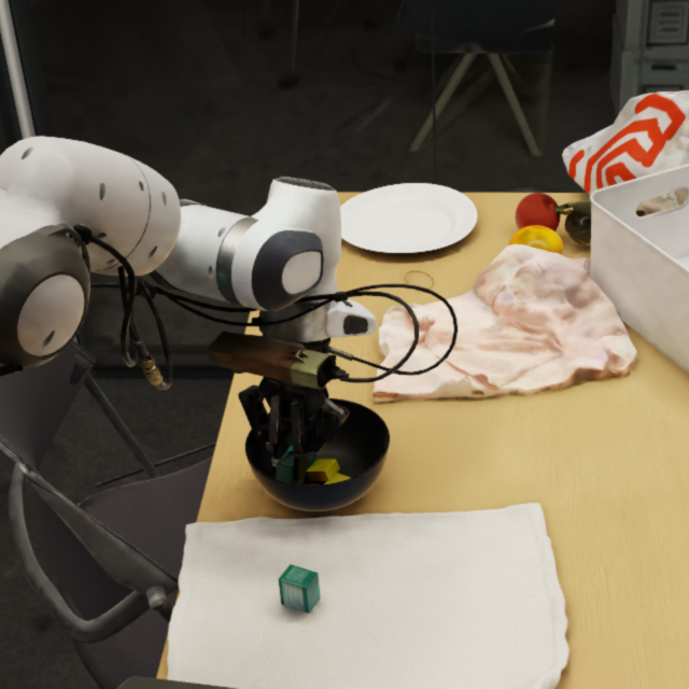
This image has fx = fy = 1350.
What's the actual width across the green block at (307, 589) in metres?
Answer: About 0.05 metres.
how far away is the green block at (307, 589) from the camera in this shot
In metres, please.
Answer: About 1.44 metres.
Compute the norm of the vector from the white plate at (426, 227) to the green block at (307, 589). In metres, please.
Answer: About 0.87 metres.
